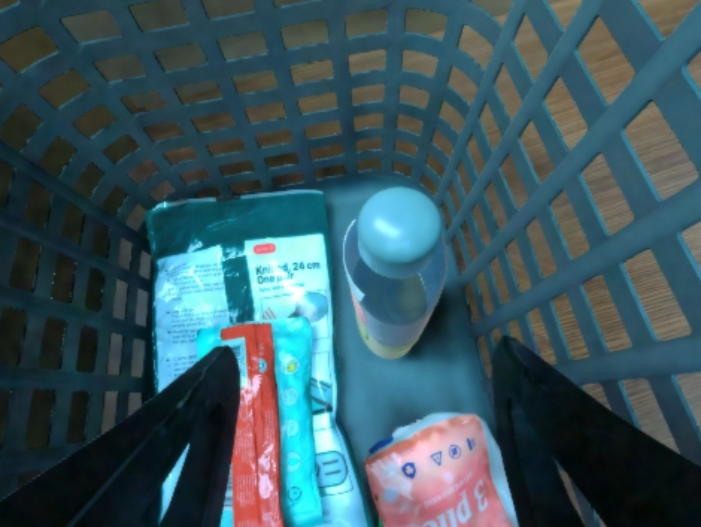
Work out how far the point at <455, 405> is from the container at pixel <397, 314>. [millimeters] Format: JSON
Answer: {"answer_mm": 139}
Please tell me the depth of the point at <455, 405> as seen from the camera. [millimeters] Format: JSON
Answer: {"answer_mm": 255}
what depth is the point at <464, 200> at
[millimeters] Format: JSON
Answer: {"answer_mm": 236}
